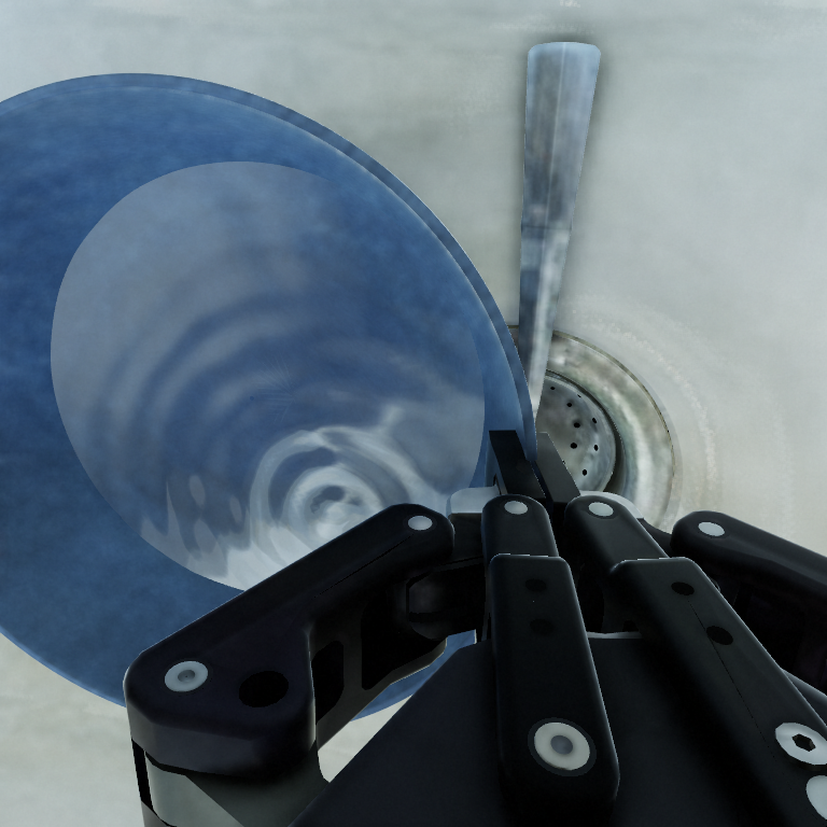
(1) Robot, is the utensil seen at (566,75) under 53mm from your finger tips? Answer in JSON.
Solution: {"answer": false}
